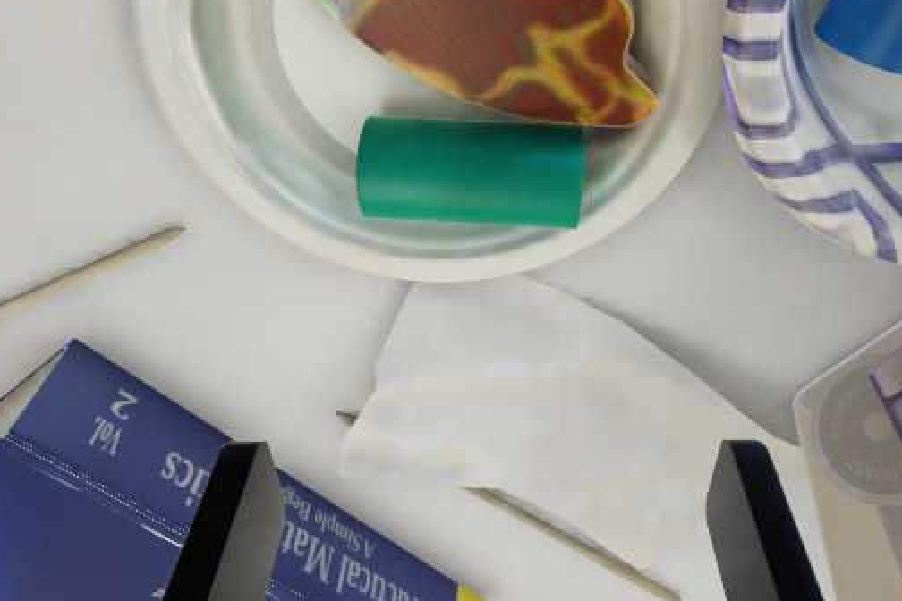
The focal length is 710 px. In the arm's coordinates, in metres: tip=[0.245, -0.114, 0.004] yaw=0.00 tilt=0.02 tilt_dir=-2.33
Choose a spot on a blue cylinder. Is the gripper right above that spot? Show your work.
Blue cylinder: pixel (890, 18)
Where the gripper would land: (497, 206)
Gap right in the picture ≈ 0.090 m
Gap up in the picture ≈ 0.050 m
Picture right, in the arm's axes = (cos(yaw), sin(yaw)) = (cos(0.00), sin(0.00)) = (1.000, 0.000)
Picture up, in the arm's axes = (-sin(yaw), cos(yaw)) = (0.000, 1.000)
Move = gap right × picture right + gap up × picture up = 0.090 × (1.000, 0.000) + 0.050 × (0.000, 1.000) = (0.090, 0.050) m
New position = tip + move = (0.245, -0.114) + (0.090, 0.050) = (0.335, -0.064) m
Length of the move = √(0.090² + 0.050²) = 0.103 m
Lined up (within 0.02 m)? 0.103 ≥ 0.02, so no
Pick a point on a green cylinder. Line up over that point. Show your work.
Green cylinder: pixel (519, 156)
Where the gripper would land: (497, 206)
Gap right in the picture ≈ 0.006 m
Gap up in the picture ≈ 0.012 m
Picture right, in the arm's axes = (cos(yaw), sin(yaw)) = (cos(0.00), sin(0.00)) = (1.000, 0.000)
Picture up, in the arm's axes = (-sin(yaw), cos(yaw)) = (0.000, 1.000)
Move = gap right × picture right + gap up × picture up = 0.006 × (1.000, 0.000) + 0.012 × (0.000, 1.000) = (0.006, 0.012) m
New position = tip + move = (0.245, -0.114) + (0.006, 0.012) = (0.251, -0.102) m
Length of the move = √(0.006² + 0.012²) = 0.013 m
Lined up to begin with (within 0.02 m)? 0.013 < 0.02, so yes
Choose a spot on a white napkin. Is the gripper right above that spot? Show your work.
White napkin: pixel (580, 440)
Where the gripper would land: (497, 206)
Gap right in the picture ≈ 0.033 m
Gap up in the picture ≈ -0.131 m
Picture right, in the arm's axes = (cos(yaw), sin(yaw)) = (cos(0.00), sin(0.00)) = (1.000, 0.000)
Picture up, in the arm's axes = (-sin(yaw), cos(yaw)) = (0.000, 1.000)
Move = gap right × picture right + gap up × picture up = 0.033 × (1.000, 0.000) + (-0.131) × (0.000, 1.000) = (0.033, -0.131) m
New position = tip + move = (0.245, -0.114) + (0.033, -0.131) = (0.278, -0.245) m
Length of the move = √(0.033² + (-0.131)²) = 0.135 m
Lined up (within 0.02 m)? 0.135 ≥ 0.02, so no
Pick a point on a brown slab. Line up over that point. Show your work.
Brown slab: pixel (503, 8)
Where the gripper would land: (497, 206)
Gap right in the picture ≈ 0.002 m
Gap up in the picture ≈ 0.048 m
Picture right, in the arm's axes = (cos(yaw), sin(yaw)) = (cos(0.00), sin(0.00)) = (1.000, 0.000)
Picture up, in the arm's axes = (-sin(yaw), cos(yaw)) = (0.000, 1.000)
Move = gap right × picture right + gap up × picture up = 0.002 × (1.000, 0.000) + 0.048 × (0.000, 1.000) = (0.002, 0.048) m
New position = tip + move = (0.245, -0.114) + (0.002, 0.048) = (0.247, -0.066) m
Length of the move = √(0.002² + 0.048²) = 0.048 m
Lined up to begin with (within 0.02 m)? 0.048 ≥ 0.02, so no
